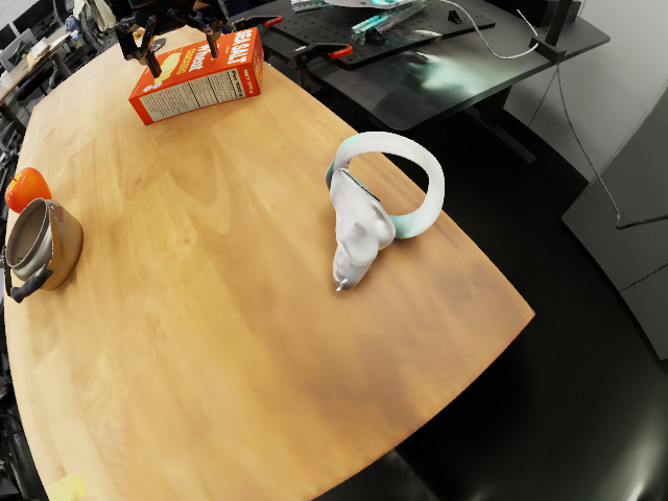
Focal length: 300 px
Which is further into the scene, the red cracker box located at (x=183, y=69) or the hand controller located at (x=378, y=231)?
[A] the red cracker box [B] the hand controller
A
Checking: how far is the spot at (x=429, y=28) from my camera right now?
[A] 18 inches [B] 86 inches [C] 51 inches [D] 30 inches
A
From where this photo was taken, how far away is the spot at (x=431, y=321)?
[A] 10 inches [B] 14 inches
A
